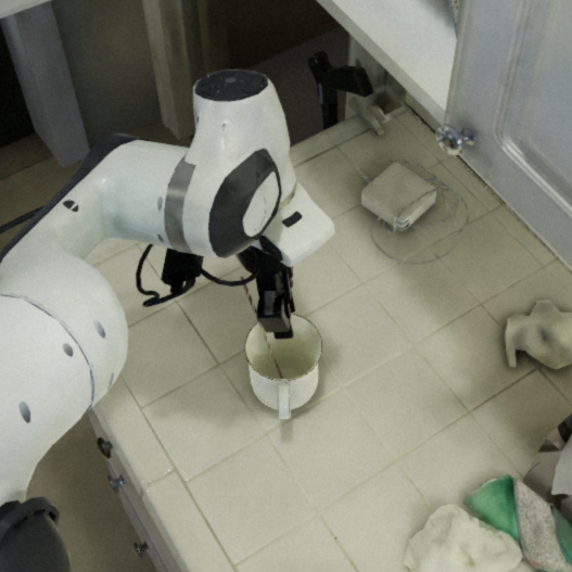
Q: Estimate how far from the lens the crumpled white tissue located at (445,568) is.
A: 107.3 cm.
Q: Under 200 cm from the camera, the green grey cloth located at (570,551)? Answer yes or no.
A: Yes.
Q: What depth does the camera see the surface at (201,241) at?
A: 85.5 cm.
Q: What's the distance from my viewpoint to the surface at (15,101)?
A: 273.9 cm.
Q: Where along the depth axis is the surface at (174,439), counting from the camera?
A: 117.4 cm.
